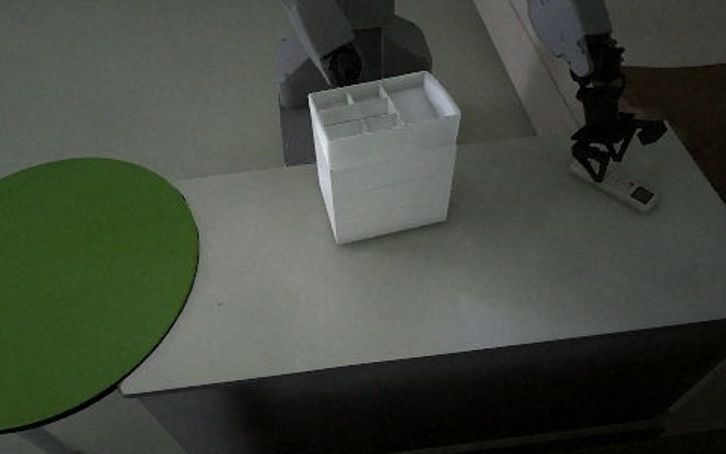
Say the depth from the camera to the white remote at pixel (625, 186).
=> 1.120 m
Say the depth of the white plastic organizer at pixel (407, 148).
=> 0.914 m
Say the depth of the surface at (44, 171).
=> 1.205 m
